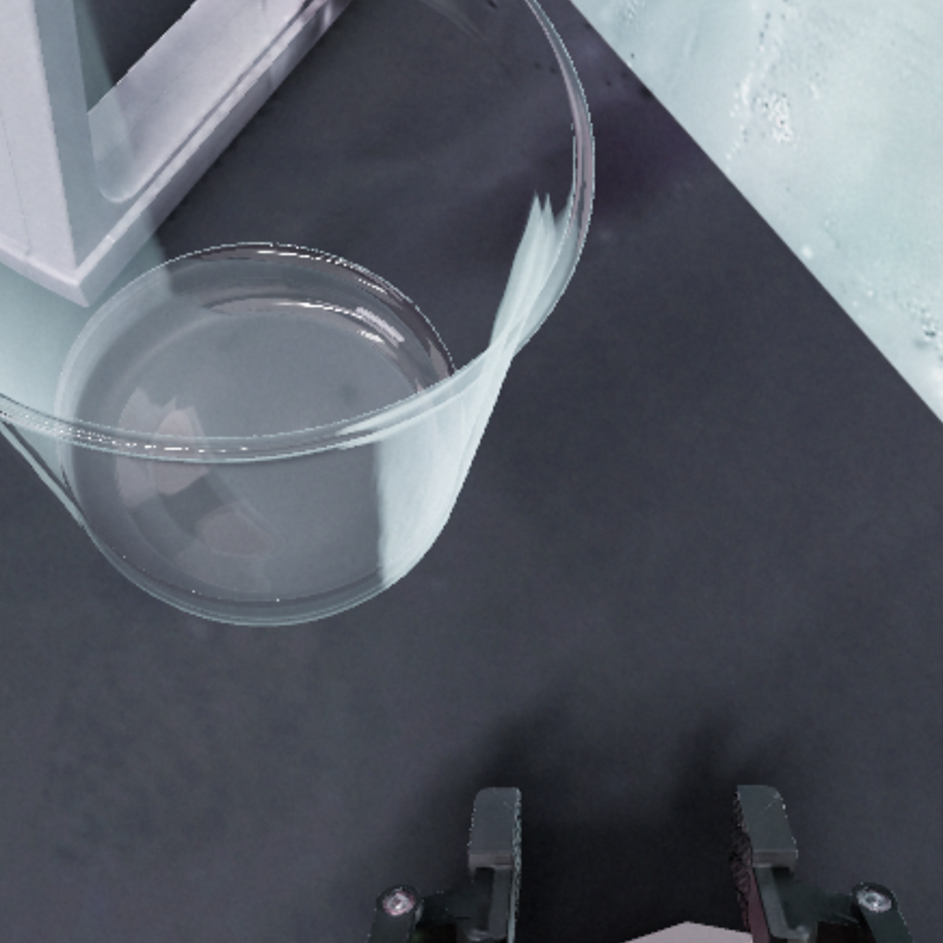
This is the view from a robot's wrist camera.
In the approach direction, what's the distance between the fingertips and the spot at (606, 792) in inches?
Looks like 1.4 inches.
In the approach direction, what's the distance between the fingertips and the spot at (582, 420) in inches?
Looks like 3.6 inches.
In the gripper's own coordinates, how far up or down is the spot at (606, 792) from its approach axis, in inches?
The TCP, moving up or down in the gripper frame to center on the spot at (606, 792), needs to go 0.7 inches down.
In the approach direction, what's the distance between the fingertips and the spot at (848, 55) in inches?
Looks like 4.5 inches.
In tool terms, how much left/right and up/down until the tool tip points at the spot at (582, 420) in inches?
0.3 inches to the left and 2.3 inches up to line up with the spot at (582, 420).
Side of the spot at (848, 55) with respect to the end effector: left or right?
Right.
